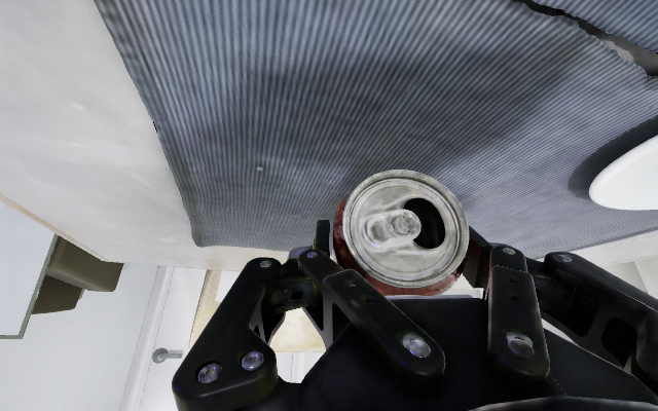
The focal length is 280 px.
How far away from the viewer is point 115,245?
0.378 metres

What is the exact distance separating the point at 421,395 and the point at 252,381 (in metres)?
0.038

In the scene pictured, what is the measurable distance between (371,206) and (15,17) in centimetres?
15.6

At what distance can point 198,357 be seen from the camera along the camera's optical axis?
71 millimetres

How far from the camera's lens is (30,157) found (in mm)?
192

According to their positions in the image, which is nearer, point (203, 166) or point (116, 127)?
point (116, 127)

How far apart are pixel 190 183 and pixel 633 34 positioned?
244 mm

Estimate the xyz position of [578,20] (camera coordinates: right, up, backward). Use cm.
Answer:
(9.0, 6.7, -10.3)

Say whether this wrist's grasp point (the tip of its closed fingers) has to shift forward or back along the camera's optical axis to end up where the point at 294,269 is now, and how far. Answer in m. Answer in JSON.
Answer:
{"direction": "back", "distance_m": 0.052}

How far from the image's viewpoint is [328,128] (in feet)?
0.508

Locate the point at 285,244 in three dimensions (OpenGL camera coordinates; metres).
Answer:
(-0.053, -0.047, -0.345)

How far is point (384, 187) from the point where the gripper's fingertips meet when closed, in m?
0.041

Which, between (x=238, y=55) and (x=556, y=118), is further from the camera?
(x=556, y=118)

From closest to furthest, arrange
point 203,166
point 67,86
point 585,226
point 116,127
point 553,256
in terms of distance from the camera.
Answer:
point 553,256
point 67,86
point 116,127
point 203,166
point 585,226

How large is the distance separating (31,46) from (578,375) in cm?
21.5

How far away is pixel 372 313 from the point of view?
0.079m

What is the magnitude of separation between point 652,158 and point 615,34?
10.8 cm

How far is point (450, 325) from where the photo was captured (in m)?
0.082

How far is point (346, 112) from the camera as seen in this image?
14.3 centimetres

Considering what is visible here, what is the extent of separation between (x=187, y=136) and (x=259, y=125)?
0.044m

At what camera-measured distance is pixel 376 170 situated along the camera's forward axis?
7.54 inches

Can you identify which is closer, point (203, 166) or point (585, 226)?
point (203, 166)

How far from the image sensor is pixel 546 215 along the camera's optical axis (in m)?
0.254

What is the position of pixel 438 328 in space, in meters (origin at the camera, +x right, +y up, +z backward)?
(0.031, -0.035, -0.081)

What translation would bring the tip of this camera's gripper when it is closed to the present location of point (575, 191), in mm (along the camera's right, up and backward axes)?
(152, 24, -45)

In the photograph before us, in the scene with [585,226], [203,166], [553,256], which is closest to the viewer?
[553,256]

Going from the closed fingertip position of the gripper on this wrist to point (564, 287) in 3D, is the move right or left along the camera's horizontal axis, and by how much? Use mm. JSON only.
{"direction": "right", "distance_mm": 56}
